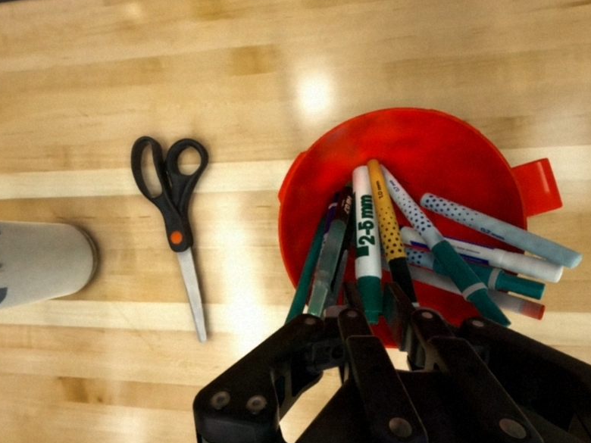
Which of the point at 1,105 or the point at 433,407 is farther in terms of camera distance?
the point at 1,105

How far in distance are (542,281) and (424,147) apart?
149 mm

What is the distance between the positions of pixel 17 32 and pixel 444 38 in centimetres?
41.7

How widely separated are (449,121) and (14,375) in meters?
0.461

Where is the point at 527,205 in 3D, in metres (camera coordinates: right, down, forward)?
(0.132, -0.008, 0.153)

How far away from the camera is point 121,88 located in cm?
28.9

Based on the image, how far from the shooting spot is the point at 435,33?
0.239 meters

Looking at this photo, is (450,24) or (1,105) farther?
(1,105)

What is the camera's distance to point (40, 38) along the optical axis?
0.308m

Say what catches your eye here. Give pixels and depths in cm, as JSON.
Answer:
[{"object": "pale blue marker", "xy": [551, 252], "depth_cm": 12.6}, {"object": "scissors", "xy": [176, 226], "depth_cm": 25.5}, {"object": "pen", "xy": [526, 305], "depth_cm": 12.8}, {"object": "thick white marker", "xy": [366, 245], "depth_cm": 18.4}, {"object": "writing utensil", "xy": [342, 207], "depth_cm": 20.0}]

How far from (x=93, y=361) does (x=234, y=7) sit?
0.367 meters

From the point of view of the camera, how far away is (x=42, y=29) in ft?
1.012

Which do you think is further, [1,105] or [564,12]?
[1,105]

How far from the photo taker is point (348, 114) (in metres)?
0.248

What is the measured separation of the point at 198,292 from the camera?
0.252 metres

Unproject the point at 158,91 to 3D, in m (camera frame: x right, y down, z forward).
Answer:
(-0.129, -0.121, 0.281)

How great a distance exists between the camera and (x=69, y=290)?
261mm

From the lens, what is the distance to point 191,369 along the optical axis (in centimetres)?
25.8
